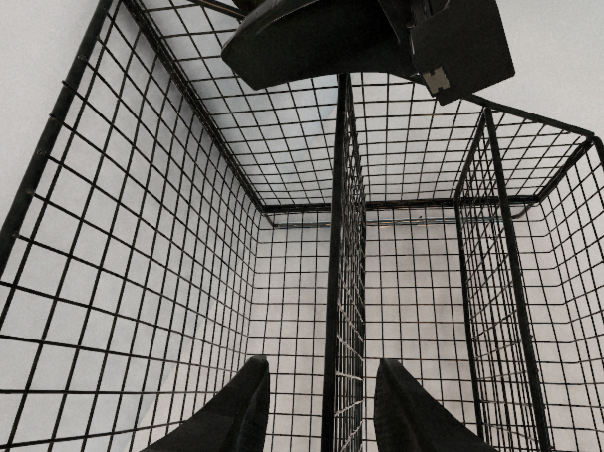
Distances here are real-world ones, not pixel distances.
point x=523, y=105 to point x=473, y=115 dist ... 51 mm
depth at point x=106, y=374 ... 244 mm
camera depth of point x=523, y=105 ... 363 mm
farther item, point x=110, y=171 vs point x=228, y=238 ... Point x=228, y=238
